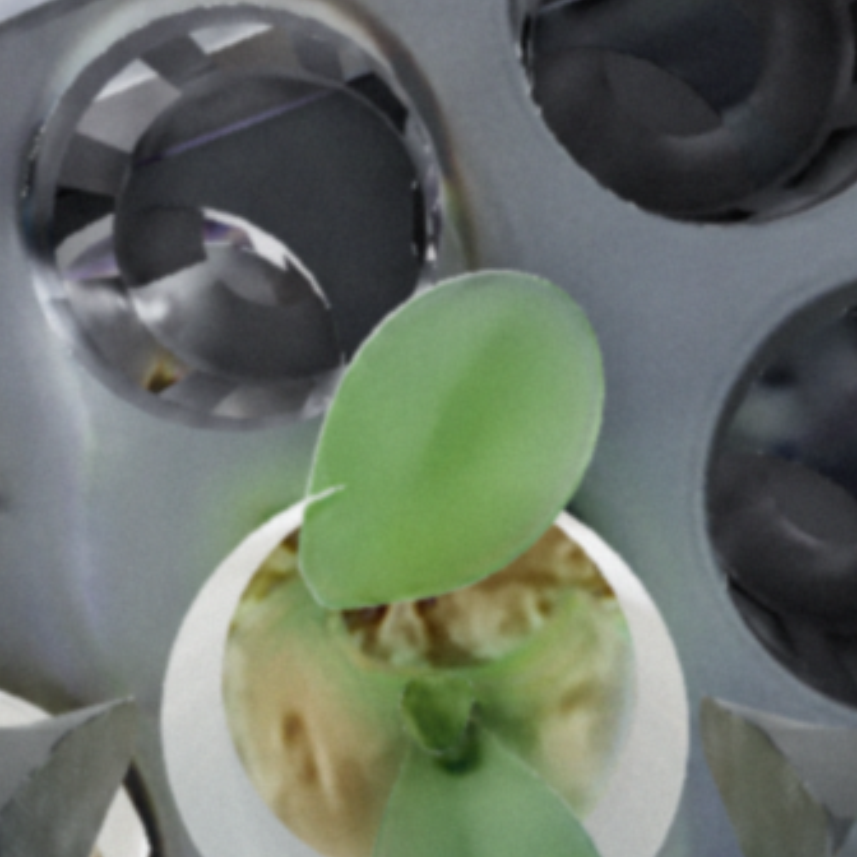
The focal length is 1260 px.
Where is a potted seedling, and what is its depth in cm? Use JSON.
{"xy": [434, 539], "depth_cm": 17.9}
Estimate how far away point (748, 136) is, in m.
0.256
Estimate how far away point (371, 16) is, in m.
0.210
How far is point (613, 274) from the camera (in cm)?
21.0
